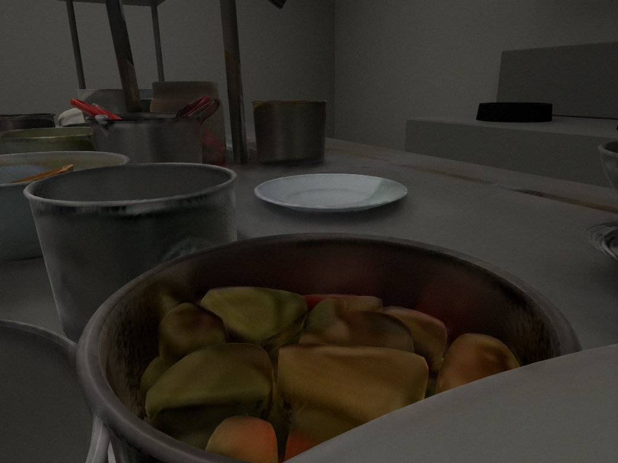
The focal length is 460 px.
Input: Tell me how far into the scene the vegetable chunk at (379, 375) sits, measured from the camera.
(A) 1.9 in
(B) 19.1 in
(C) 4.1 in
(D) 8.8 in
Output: (C)
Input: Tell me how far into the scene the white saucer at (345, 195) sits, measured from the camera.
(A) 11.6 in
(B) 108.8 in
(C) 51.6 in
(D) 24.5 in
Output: (D)
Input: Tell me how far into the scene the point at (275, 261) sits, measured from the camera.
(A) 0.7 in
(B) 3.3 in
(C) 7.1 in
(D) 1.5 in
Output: (C)
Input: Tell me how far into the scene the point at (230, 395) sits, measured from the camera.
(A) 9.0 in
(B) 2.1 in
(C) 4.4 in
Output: (C)
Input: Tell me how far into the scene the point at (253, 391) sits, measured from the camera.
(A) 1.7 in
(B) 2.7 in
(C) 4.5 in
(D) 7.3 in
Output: (C)
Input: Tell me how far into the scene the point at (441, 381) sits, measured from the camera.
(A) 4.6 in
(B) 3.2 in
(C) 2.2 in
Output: (A)
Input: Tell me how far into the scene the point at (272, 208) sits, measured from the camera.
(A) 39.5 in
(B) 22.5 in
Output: (B)
